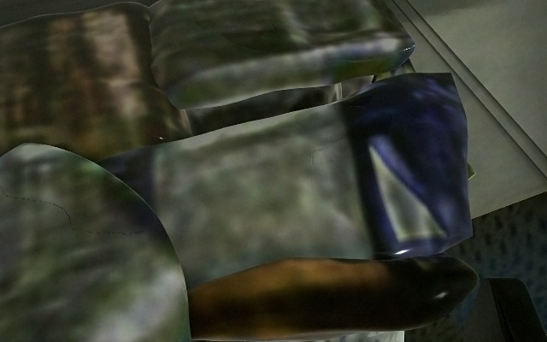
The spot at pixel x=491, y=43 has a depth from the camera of 198 mm.
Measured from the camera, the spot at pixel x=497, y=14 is 189 mm away.
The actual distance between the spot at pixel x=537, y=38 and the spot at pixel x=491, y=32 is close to 21 mm.
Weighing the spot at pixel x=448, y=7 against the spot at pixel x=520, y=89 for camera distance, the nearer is the spot at pixel x=448, y=7.
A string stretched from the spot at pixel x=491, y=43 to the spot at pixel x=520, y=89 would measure 32 mm.
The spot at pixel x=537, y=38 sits 202 mm from the camera.
